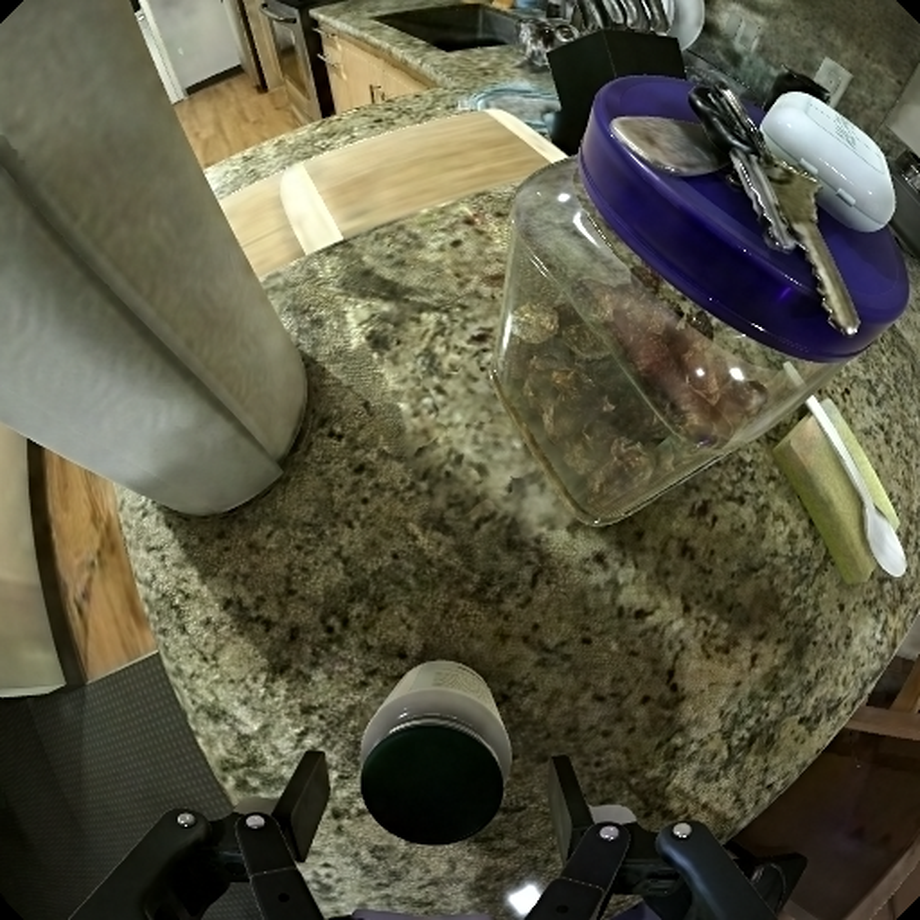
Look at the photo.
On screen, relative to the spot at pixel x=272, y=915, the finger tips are higher.
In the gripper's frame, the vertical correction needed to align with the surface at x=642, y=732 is 1.4 in down.
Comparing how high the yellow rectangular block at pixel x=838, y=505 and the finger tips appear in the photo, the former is higher.
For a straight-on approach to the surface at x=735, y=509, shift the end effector 6.9 in to the right and 3.2 in up.
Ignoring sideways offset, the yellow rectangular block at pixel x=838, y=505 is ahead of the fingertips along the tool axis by 2.9 in.
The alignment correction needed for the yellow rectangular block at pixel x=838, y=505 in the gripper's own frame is 9.9 in to the right and 3.2 in up.
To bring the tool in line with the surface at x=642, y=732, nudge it right.
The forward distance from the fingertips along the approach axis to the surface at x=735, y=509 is 3.8 in.
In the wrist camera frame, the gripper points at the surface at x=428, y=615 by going up.
